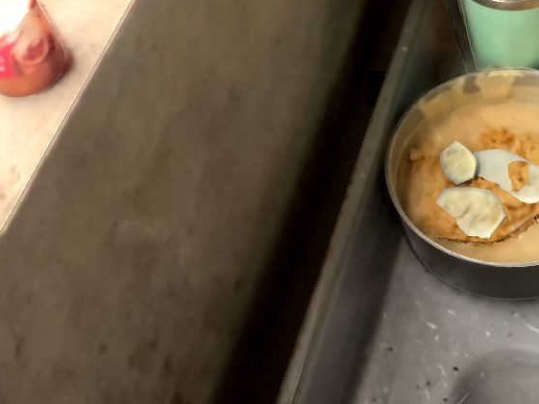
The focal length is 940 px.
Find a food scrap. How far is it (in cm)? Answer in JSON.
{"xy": [455, 156], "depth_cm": 69.4}
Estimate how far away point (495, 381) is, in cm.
65.4
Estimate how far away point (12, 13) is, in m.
0.428
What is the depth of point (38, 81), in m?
0.449
